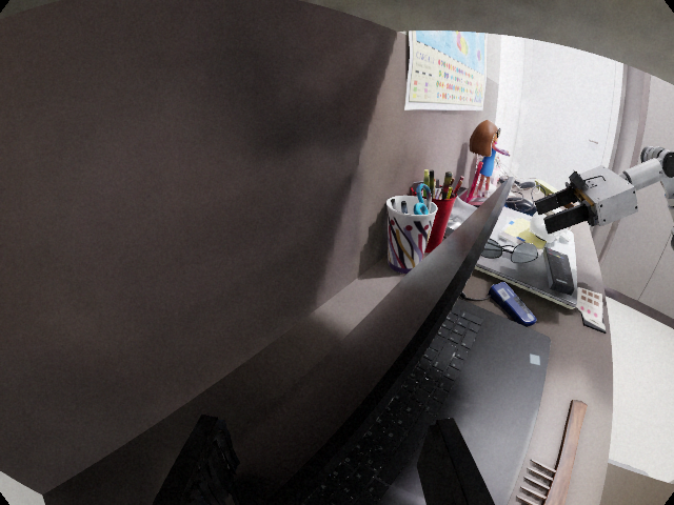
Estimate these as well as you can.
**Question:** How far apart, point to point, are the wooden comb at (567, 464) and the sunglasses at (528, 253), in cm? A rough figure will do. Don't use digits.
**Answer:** thirty-eight centimetres

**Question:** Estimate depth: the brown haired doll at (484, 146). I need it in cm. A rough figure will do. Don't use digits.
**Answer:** sixty-six centimetres

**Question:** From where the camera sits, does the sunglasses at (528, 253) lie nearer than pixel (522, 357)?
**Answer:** no

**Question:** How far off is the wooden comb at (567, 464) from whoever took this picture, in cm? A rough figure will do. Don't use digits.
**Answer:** seventeen centimetres

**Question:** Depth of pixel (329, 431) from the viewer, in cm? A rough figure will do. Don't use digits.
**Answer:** seven centimetres

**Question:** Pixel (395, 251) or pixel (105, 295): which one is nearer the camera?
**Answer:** pixel (105, 295)

